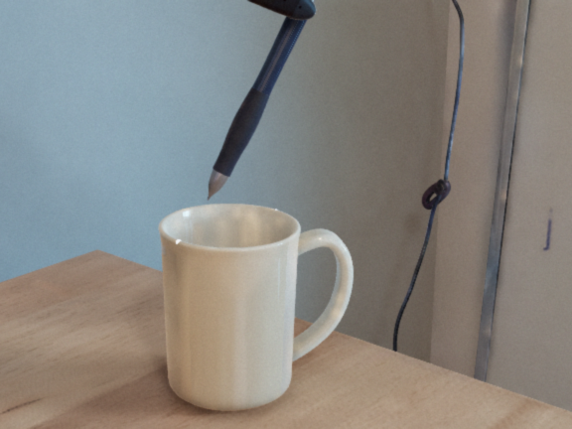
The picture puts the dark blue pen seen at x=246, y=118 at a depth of 0.572 m.
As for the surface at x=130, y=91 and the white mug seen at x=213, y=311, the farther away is the surface at x=130, y=91.
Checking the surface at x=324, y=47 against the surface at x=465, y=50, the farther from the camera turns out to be the surface at x=465, y=50.
